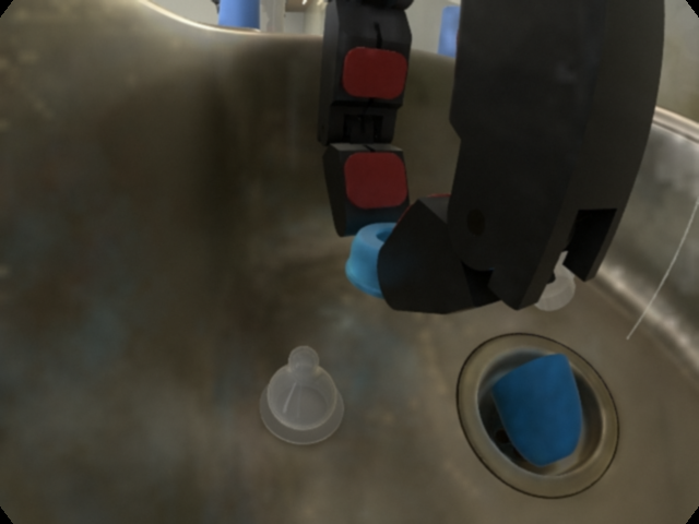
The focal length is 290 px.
Question: Can you see whether the surface at 316,450 or the surface at 613,349 is farther from the camera? Reply in plain English.
Answer: Farther: the surface at 613,349

Question: What's the camera depth reading for the surface at 666,312? Roughly is fine. Reply in plain English.
Answer: I'd estimate 15 cm.

Question: In this picture, how far from the camera is the surface at 199,347? Roughly is fine. Reply in plain English.
Answer: I'd say 11 cm.

Question: Need to know the nearer one: the surface at 338,88 or the surface at 436,163. Reply in plain English.
Answer: The surface at 338,88 is the nearer one.

Question: Can you tell how far the surface at 380,173 is from the camera? Roughly is fine. Reply in plain English.
Answer: Close to 15 cm.

Question: The surface at 380,173 from the surface at 613,349, distance? Roughly is fine. Reply in plain English.
Answer: It comes to 22 cm.

